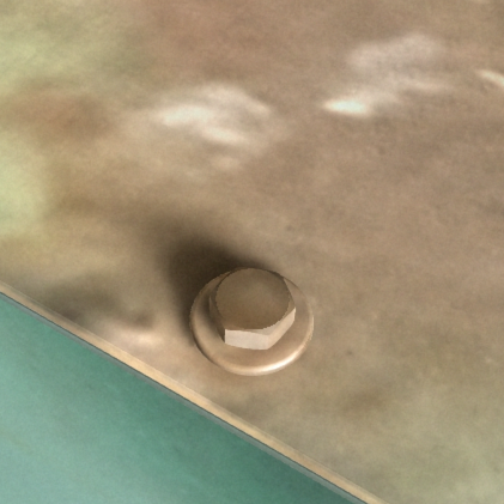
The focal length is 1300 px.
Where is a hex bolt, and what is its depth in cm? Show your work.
Pixel: (249, 301)
Endpoints: (209, 308), (295, 308)
Apparent span = 295 - 209 = 86 px
True span ≈ 1.6 cm
Depth = focal length × true span / apparent span = 1300 × 1.6 / 86 = 24.2 cm
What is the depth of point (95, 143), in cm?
27.7
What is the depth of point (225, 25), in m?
0.299
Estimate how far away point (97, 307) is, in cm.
25.4
